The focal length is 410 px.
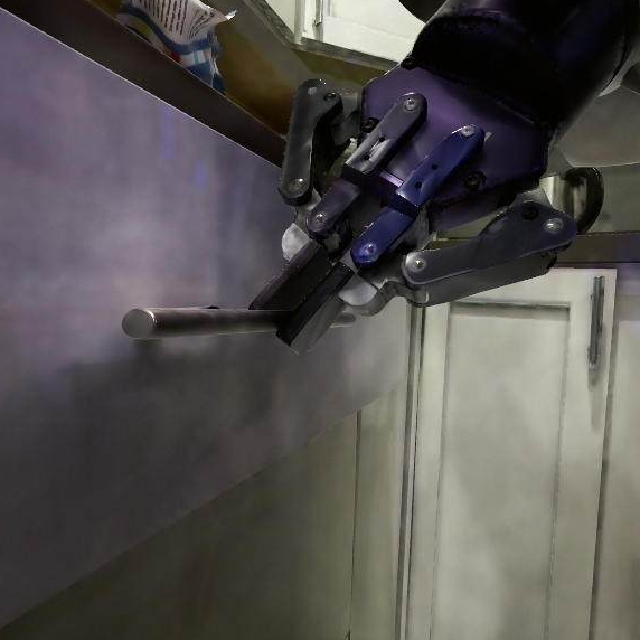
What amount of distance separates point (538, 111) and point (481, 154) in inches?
1.01

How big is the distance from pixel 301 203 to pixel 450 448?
64.5 centimetres

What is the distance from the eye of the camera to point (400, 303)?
0.41m

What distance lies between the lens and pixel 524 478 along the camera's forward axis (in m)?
0.65

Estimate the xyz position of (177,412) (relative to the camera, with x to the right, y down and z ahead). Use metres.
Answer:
(-0.053, 0.034, 0.152)

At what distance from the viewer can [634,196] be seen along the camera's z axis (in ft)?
3.55

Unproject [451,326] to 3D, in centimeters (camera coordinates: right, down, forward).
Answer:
(22.6, 1.1, 69.6)

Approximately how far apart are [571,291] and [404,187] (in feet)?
1.89

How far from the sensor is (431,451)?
709mm

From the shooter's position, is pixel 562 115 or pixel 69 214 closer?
pixel 69 214

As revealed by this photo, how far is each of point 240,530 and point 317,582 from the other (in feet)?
0.54

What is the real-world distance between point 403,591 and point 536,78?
0.79 meters

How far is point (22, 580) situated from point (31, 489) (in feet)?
0.08

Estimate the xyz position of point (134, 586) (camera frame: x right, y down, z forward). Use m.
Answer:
(-0.090, 0.131, 0.201)

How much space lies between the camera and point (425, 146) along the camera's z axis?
0.16m

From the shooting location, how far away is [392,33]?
933 mm

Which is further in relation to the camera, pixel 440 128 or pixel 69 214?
pixel 440 128

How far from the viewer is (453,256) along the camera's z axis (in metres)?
0.14

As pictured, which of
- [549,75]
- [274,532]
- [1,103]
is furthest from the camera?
[274,532]

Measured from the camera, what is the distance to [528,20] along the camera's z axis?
13.5 cm

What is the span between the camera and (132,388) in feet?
0.44

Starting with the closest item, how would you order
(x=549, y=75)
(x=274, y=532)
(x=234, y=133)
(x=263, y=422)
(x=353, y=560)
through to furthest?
(x=549, y=75), (x=263, y=422), (x=234, y=133), (x=274, y=532), (x=353, y=560)

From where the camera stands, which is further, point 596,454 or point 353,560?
point 596,454
